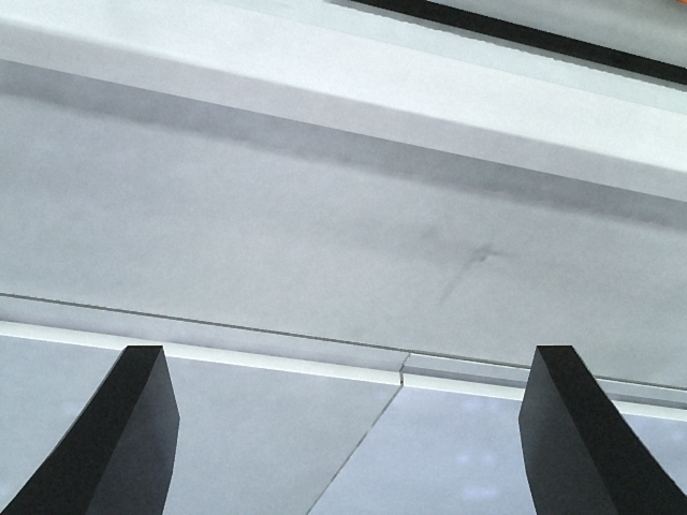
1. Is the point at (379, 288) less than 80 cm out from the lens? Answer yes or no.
yes
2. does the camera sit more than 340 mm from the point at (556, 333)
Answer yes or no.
yes
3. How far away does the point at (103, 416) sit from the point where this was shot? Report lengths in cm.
Looks like 10.5 cm.
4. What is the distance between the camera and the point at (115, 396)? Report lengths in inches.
Depth: 4.3 in.
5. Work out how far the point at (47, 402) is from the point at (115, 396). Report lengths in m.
It's about 0.479 m.
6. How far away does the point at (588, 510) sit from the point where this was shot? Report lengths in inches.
It's 3.9 in away.
